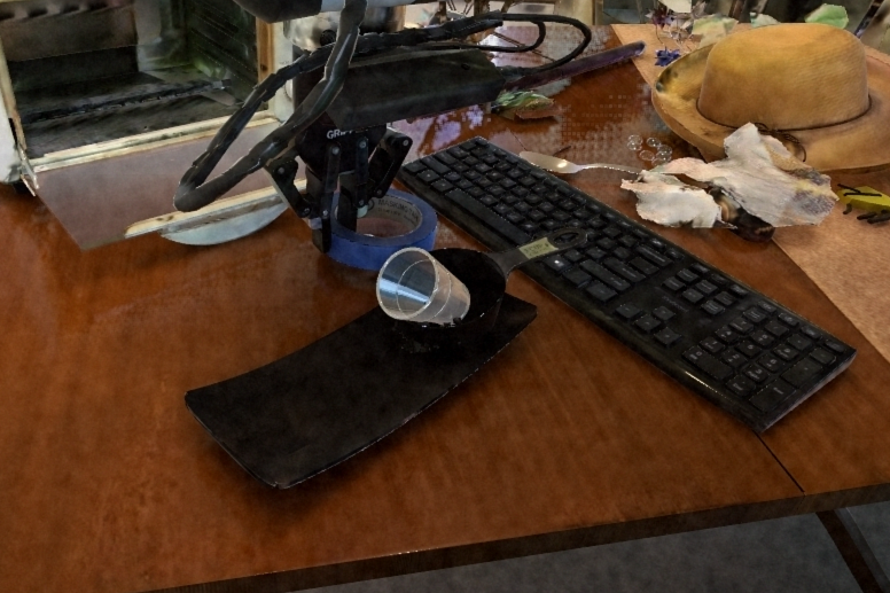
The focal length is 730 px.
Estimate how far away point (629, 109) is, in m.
1.011
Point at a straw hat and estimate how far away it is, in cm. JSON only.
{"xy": [795, 94], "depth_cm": 82.5}
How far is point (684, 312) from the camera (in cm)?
60.2
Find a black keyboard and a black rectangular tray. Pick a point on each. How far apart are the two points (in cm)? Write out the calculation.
Black keyboard: at (747, 349), depth ≈ 56.3 cm
Black rectangular tray: at (283, 428), depth ≈ 47.1 cm
Gap in the image plane ≈ 34.7 cm
Depth gap = 56.3 − 47.1 = 9.2 cm
Straight-line distance = √(gap in the image plane² + depth gap²) = √(34.7² + 9.2²) = 35.9 cm
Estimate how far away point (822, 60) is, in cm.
81.1
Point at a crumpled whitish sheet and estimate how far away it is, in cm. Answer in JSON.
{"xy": [765, 169], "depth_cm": 78.7}
